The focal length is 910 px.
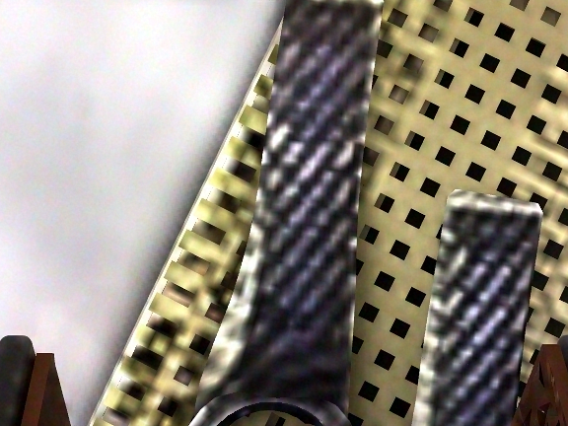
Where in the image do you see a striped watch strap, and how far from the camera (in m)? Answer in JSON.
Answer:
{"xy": [488, 282], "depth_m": 0.185}

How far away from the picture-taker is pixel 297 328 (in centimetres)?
17.9

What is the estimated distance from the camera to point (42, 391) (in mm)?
111

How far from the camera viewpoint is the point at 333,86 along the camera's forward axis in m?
0.18

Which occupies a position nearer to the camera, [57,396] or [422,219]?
[57,396]

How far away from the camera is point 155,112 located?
0.20 metres

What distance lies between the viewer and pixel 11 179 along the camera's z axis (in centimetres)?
19.5

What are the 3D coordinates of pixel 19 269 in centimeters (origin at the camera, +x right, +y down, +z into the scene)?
(-5.7, 1.2, 19.5)

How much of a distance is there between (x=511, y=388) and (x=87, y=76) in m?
0.11

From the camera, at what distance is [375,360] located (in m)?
0.20

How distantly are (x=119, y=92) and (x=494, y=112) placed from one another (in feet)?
0.26

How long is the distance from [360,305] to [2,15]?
99 millimetres

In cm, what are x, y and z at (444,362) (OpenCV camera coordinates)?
(3.2, 3.0, 18.5)

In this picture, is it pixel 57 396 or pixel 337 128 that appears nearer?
pixel 57 396

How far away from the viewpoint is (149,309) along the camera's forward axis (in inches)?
7.34

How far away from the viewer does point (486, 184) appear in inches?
7.42

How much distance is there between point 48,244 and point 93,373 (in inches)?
1.16
